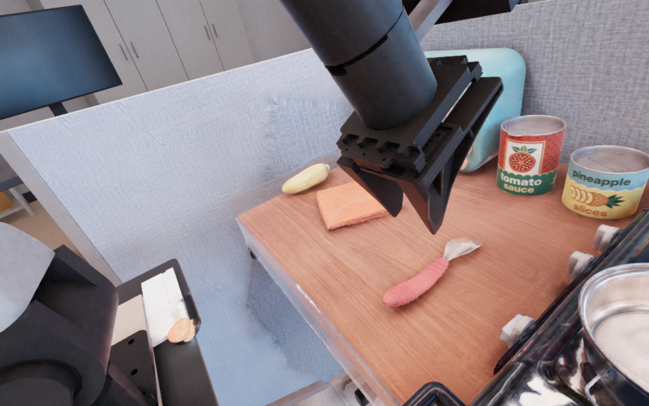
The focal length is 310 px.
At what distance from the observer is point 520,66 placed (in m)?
0.412

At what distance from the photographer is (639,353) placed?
0.174m

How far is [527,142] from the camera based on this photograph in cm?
35.7

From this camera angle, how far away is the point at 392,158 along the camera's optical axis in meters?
0.204

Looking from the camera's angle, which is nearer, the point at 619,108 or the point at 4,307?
the point at 4,307

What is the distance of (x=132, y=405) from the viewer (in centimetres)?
22.0

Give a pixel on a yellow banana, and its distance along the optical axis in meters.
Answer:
(306, 176), 0.508 meters

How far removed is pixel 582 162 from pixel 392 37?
0.992 feet

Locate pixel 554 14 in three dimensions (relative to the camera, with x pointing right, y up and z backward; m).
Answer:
(0.278, 0.228, -0.377)

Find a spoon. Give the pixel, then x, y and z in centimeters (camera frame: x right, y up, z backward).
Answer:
(419, 285), at (8.9, -7.8, -29.5)

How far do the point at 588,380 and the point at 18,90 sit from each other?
1.917 meters

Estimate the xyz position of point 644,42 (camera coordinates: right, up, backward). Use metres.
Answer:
(0.334, 0.167, -0.325)

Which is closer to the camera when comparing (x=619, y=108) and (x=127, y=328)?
(x=127, y=328)

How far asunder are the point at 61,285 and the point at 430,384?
0.759ft

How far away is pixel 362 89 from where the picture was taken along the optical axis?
7.56 inches

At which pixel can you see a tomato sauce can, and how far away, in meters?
(525, 160), 0.368 meters

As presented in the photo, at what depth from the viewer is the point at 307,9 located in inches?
6.29

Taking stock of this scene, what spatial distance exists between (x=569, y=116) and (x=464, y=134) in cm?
31.6

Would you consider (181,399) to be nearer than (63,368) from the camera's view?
No

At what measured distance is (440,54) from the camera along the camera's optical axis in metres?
0.480
